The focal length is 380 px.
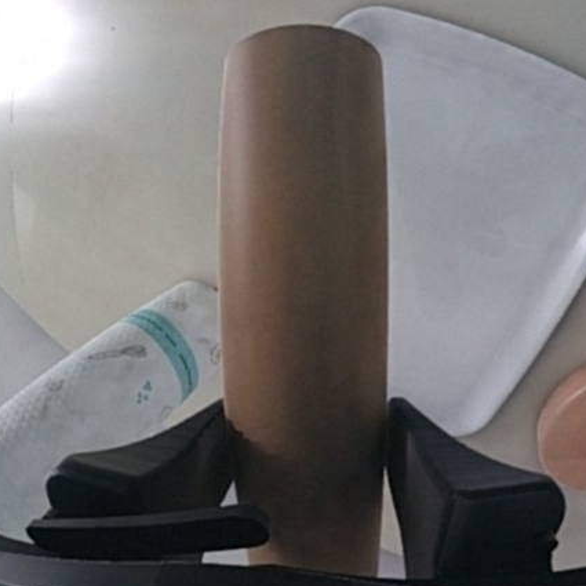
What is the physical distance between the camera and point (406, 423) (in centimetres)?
9.3

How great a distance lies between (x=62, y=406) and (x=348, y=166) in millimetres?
205

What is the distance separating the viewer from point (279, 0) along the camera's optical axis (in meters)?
0.20

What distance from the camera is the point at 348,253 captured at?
3.48 inches

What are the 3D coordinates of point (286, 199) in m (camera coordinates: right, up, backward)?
(-0.002, 0.022, -0.086)

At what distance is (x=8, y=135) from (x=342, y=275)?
22.23 inches

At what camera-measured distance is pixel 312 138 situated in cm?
8.4

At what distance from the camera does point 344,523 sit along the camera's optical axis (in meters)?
0.09

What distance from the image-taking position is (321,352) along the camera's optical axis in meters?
0.09

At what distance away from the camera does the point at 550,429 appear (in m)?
0.21

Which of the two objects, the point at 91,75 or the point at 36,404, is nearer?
the point at 36,404

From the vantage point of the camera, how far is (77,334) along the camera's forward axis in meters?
0.49

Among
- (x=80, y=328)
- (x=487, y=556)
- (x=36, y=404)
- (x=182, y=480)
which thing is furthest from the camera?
(x=80, y=328)

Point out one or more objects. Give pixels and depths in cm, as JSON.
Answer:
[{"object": "empty brown cardboard tube", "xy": [332, 375], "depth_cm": 8.9}]

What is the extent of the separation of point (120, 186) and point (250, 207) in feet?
0.97

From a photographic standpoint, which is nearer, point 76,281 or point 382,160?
point 382,160

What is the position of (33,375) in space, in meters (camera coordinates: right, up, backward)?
(-0.397, -0.119, -0.477)

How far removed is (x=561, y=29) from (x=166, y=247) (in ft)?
1.12
